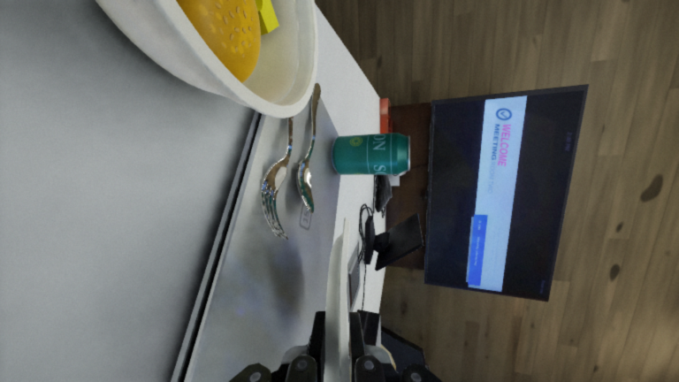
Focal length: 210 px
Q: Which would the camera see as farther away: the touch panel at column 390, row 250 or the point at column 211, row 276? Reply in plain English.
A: The farther one is the touch panel at column 390, row 250.
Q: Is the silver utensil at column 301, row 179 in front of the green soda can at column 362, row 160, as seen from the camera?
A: yes
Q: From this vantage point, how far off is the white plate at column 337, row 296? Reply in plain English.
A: It's about 5.0 in away.
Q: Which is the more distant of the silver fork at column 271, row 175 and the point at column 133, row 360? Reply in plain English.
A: My answer is the silver fork at column 271, row 175.
